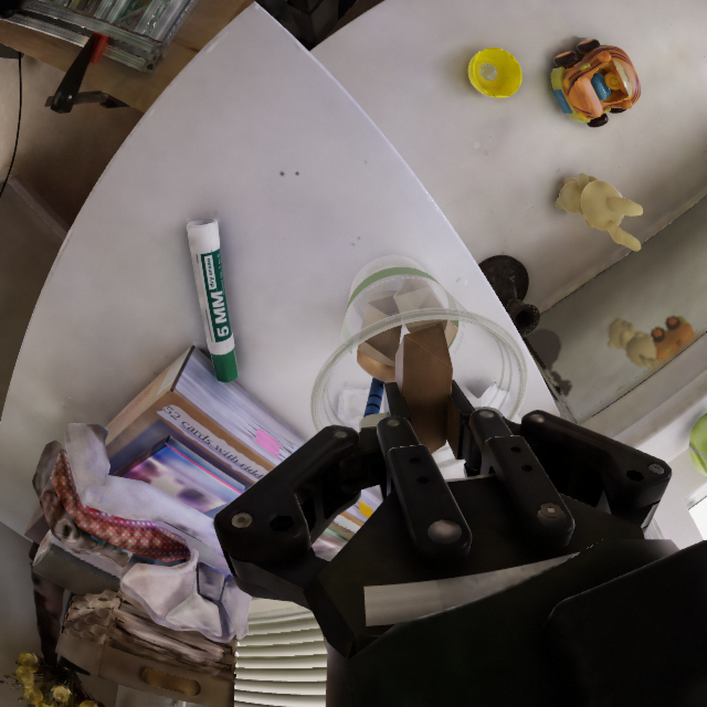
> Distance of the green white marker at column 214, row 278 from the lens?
211 millimetres
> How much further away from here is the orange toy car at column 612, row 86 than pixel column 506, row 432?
150 millimetres
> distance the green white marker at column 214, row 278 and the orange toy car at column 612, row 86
458 millimetres
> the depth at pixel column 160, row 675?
398 millimetres
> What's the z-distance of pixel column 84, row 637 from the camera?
288 millimetres
